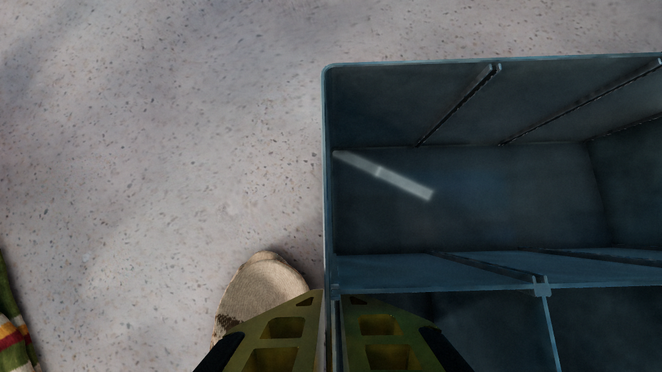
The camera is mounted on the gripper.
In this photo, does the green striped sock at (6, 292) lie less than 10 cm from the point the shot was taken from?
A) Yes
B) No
B) No
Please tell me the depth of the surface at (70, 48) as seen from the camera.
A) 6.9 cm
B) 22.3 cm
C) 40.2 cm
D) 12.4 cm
B) 22.3 cm
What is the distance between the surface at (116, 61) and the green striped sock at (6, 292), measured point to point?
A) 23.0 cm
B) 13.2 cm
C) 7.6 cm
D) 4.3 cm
A) 23.0 cm
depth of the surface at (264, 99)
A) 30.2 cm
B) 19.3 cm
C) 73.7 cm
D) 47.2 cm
B) 19.3 cm
